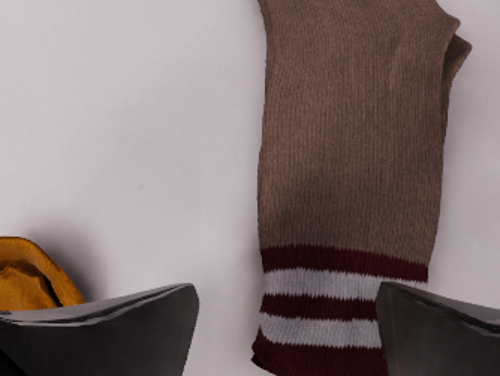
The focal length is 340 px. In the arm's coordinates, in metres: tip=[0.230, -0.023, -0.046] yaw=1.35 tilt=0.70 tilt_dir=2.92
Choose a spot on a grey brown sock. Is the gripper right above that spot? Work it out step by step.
Grey brown sock: pixel (370, 144)
Spot straight below the gripper: (288, 265)
Offset right in the image ≈ 0.035 m
Offset up in the image ≈ 0.052 m
Image right, in the arm's axes = (cos(yaw), sin(yaw)) = (cos(1.35), sin(1.35)) = (0.219, 0.976)
Image up, in the arm's axes = (-sin(yaw), cos(yaw)) = (-0.976, 0.219)
Move = offset right × image right + offset up × image up = 0.035 × (0.219, 0.976) + 0.052 × (-0.976, 0.219) = (-0.043, 0.046) m
Goal = tip + move = (0.230, -0.023) + (-0.043, 0.046) = (0.187, 0.023) m
Distance to move = √((-0.043)² + 0.046²) = 0.063 m
Lined up (within 0.02 m)? 0.063 ≥ 0.02, so no
